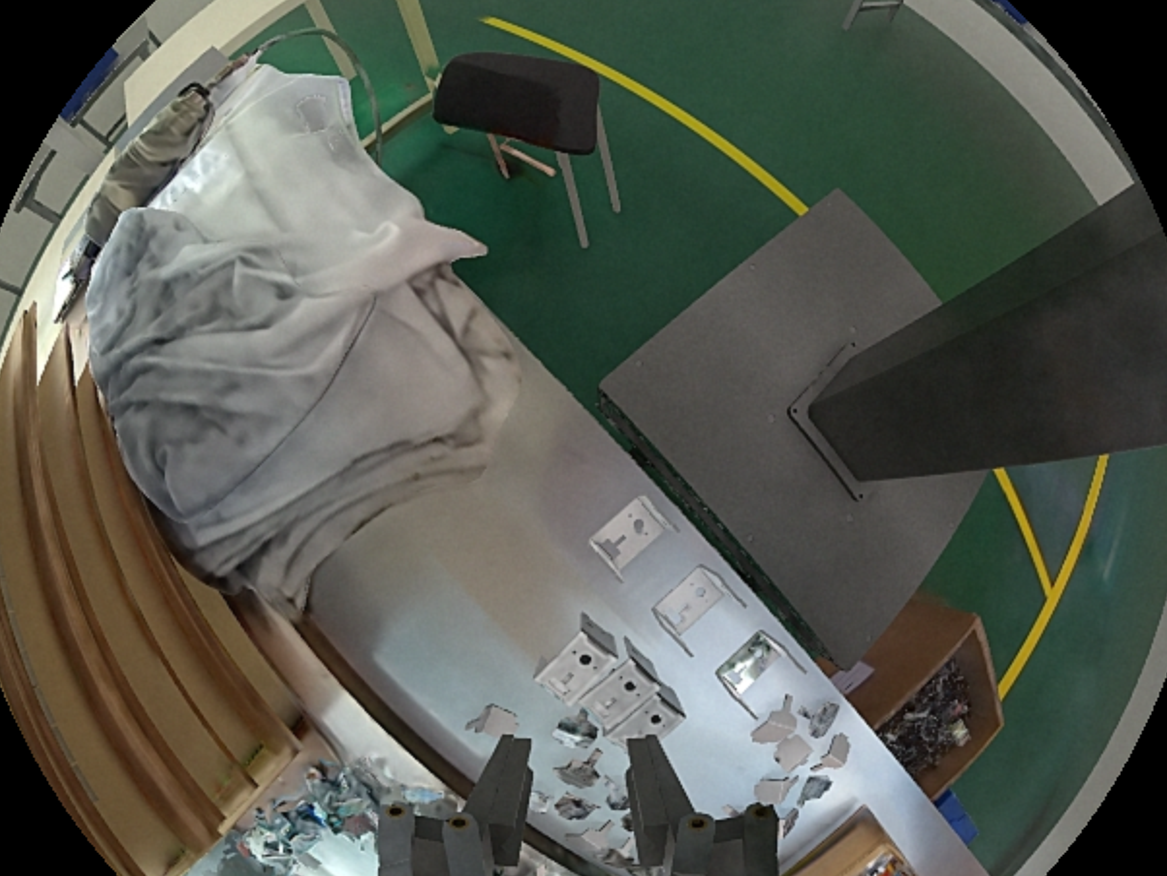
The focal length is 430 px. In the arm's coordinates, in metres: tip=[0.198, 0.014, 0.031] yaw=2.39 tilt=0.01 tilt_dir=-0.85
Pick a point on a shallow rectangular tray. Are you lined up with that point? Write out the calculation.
Shallow rectangular tray: pixel (859, 830)
Where the gripper would land: (581, 703)
Gap right in the image: about 0.183 m
Gap up in the image: about -0.118 m
Image right, in the arm's axes = (cos(yaw), sin(yaw)) = (cos(2.39), sin(2.39)) = (-0.731, 0.683)
Image up, in the arm's axes = (-sin(yaw), cos(yaw)) = (-0.683, -0.731)
Move = gap right * image right + gap up * image up = 0.183 * (-0.731, 0.683) + (-0.118) * (-0.683, -0.731) = (-0.053, 0.211) m
Goal = tip + move = (0.198, 0.014) + (-0.053, 0.211) = (0.145, 0.225) m
Distance to move = sqrt((-0.053)^2 + 0.211^2) = 0.218 m
Lined up (within 0.02 m)? 0.218 >= 0.02, so no
